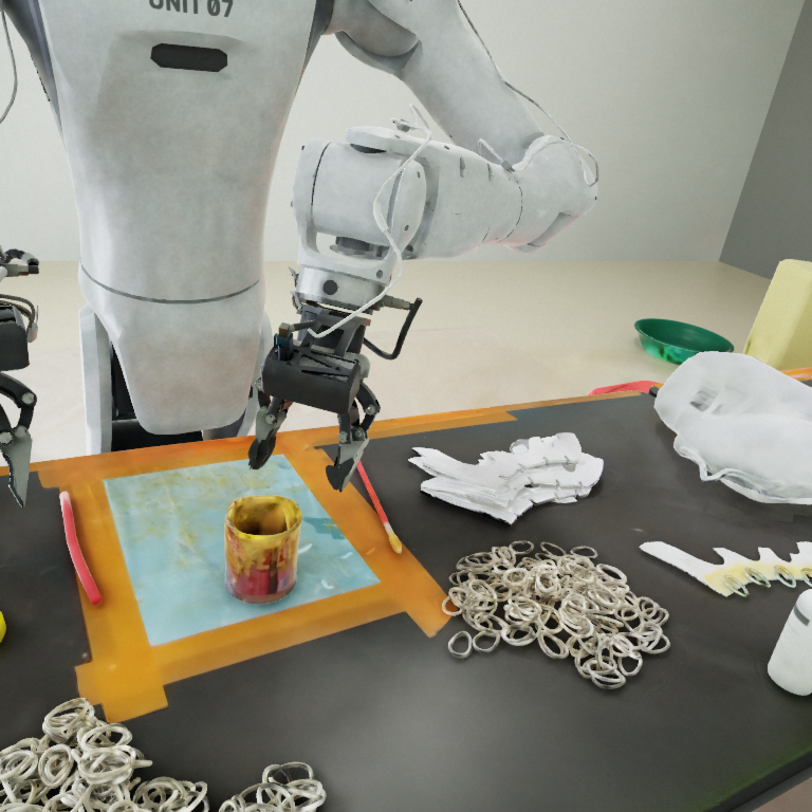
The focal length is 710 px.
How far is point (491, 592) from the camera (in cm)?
66.3
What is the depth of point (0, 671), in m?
0.53
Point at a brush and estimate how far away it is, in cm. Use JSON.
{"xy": [74, 553], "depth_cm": 63.9}
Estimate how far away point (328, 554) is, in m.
0.70
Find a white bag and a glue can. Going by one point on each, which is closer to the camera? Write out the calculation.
White bag: at (744, 423), depth ≈ 93.3 cm
Glue can: at (264, 528), depth ≈ 66.7 cm
Comparison: 66.7 < 93.3
Closer to the camera: glue can
